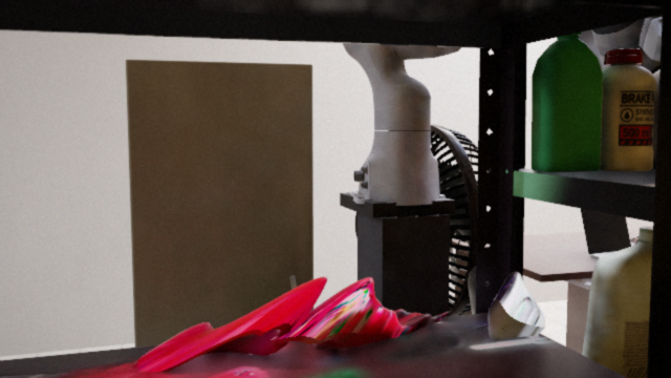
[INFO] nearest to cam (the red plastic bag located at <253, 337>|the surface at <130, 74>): The red plastic bag located at <253, 337>.
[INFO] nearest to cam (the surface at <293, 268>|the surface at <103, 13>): The surface at <103, 13>.
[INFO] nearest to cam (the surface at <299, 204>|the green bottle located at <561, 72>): The green bottle located at <561, 72>.
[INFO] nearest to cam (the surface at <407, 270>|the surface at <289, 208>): The surface at <407, 270>.
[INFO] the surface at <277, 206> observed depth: 1.5 meters.
